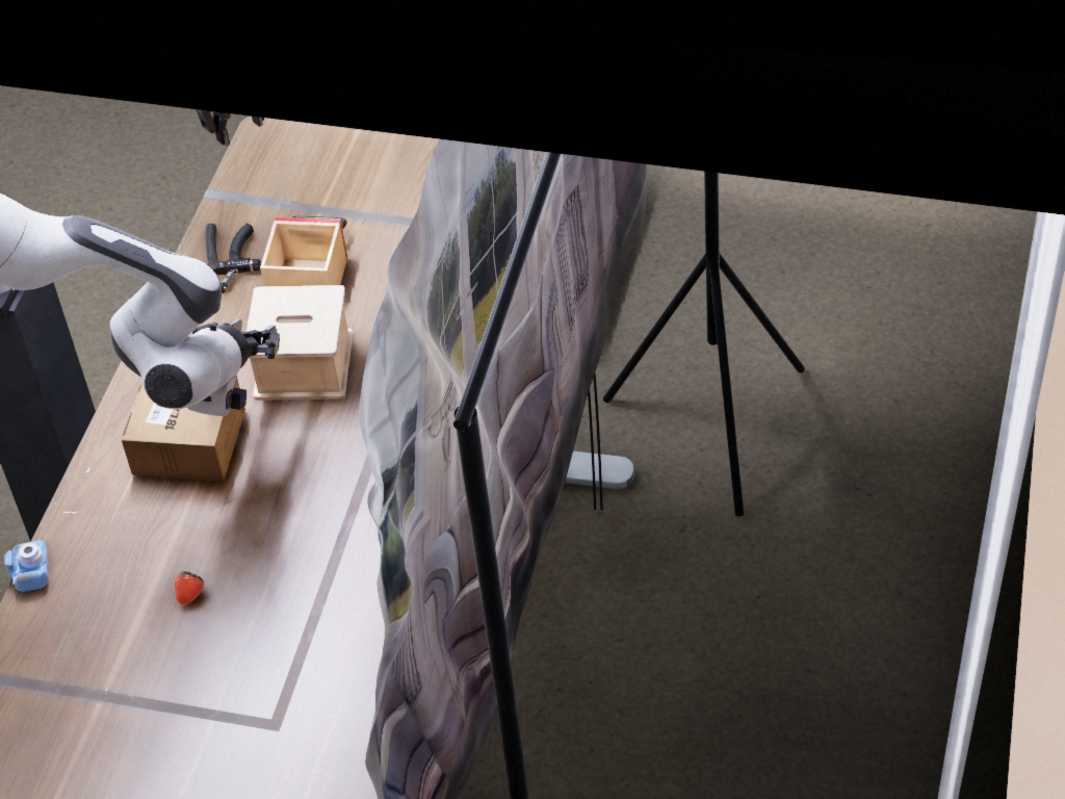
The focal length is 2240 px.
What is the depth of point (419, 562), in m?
2.881
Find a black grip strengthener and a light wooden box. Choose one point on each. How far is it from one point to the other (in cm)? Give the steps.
Black grip strengthener: pixel (240, 265), depth ≈ 381.1 cm
Light wooden box: pixel (318, 376), depth ≈ 358.8 cm
Difference in the image plane ≈ 24.4 cm
Depth difference = 381.1 − 358.8 = 22.3 cm
Distance = √(difference in the image plane² + depth difference²) = √(24.4² + 22.3²) = 33.1 cm
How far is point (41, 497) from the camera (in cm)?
420.9
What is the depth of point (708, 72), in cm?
165.3
